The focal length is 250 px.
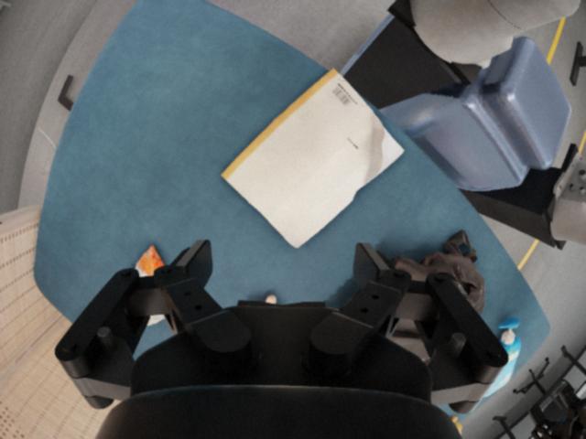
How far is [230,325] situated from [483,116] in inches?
20.64

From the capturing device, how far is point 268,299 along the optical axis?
0.364m

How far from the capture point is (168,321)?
9.5 cm

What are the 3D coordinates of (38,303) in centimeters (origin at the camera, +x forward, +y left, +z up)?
(42.7, 71.0, -23.4)

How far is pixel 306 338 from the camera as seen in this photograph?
6.8 cm

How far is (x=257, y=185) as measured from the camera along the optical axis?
332mm

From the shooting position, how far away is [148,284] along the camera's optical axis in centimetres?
9.5

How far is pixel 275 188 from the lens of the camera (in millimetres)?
335

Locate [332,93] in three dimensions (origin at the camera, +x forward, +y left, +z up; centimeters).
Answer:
(30.2, -5.2, 16.5)

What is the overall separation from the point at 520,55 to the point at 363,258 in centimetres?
51.0

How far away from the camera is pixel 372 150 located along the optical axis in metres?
0.322

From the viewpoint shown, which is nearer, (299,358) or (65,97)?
(299,358)

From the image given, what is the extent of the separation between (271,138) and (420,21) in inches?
11.05

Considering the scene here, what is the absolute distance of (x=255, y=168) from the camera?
0.327 meters

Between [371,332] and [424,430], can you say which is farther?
[371,332]

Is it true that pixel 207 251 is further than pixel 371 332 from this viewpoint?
Yes

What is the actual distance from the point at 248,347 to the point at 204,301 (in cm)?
2.5
